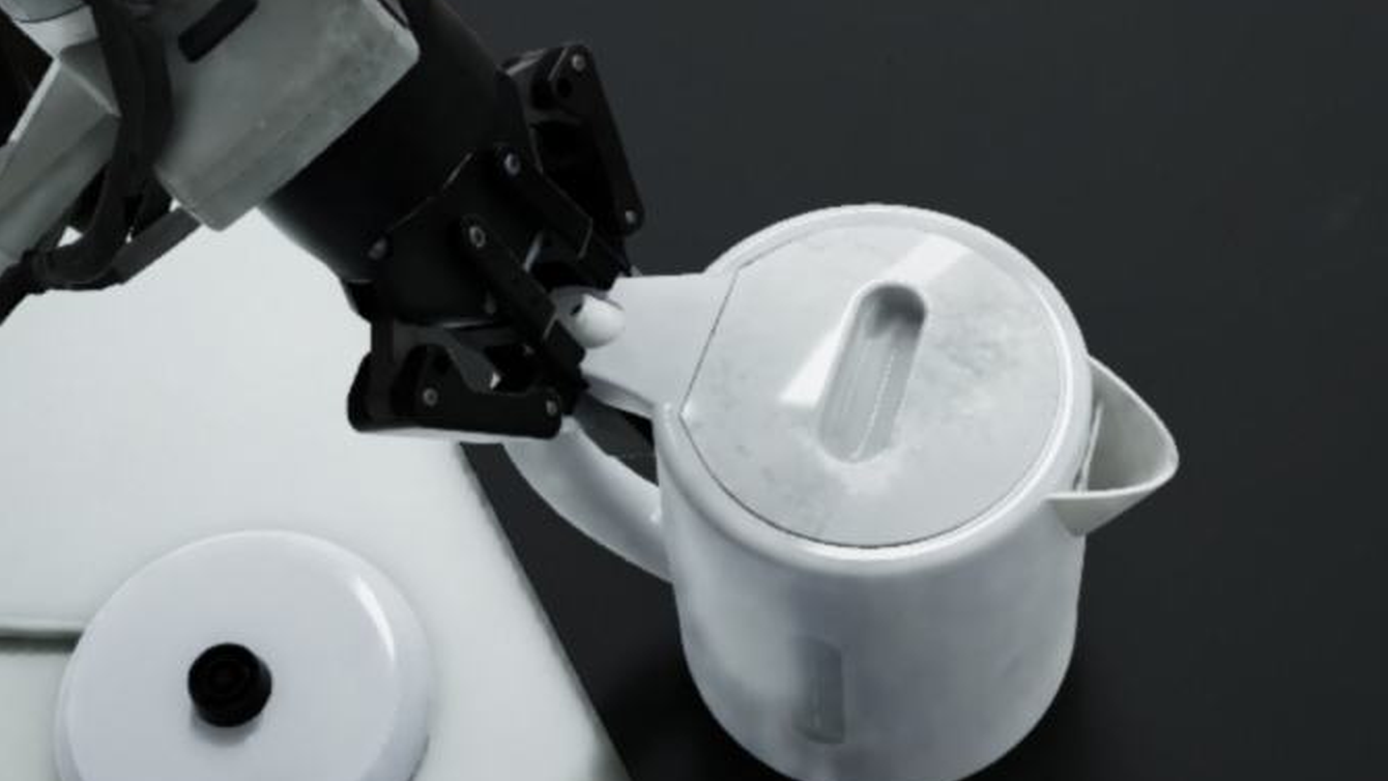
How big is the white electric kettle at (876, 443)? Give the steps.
True size ≈ 14.5 cm
Edge pixels: (677, 602), (1062, 296)
Apparent size = √((1062 − 677)² + (602 − 296)²) = 492 px
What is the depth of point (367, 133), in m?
0.56
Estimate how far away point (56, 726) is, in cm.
80.0
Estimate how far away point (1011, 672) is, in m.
0.67
